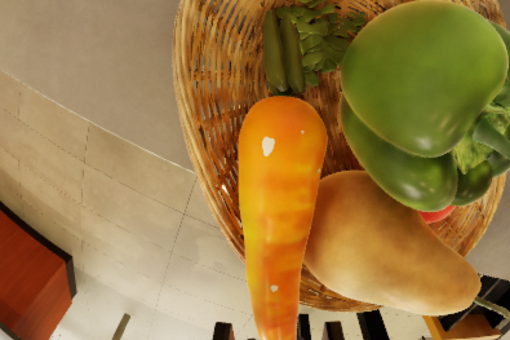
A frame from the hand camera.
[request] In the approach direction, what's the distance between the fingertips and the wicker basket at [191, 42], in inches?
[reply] 1.1
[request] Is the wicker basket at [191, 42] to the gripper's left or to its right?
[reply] left
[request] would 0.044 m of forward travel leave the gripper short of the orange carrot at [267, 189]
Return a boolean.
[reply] false
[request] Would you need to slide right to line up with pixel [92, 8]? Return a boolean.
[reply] false
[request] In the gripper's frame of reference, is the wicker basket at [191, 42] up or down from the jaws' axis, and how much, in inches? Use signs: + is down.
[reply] -4.7
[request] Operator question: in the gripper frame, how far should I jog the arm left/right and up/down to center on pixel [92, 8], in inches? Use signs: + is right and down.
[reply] -5.0, -6.4
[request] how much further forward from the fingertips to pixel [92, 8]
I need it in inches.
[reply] 3.2
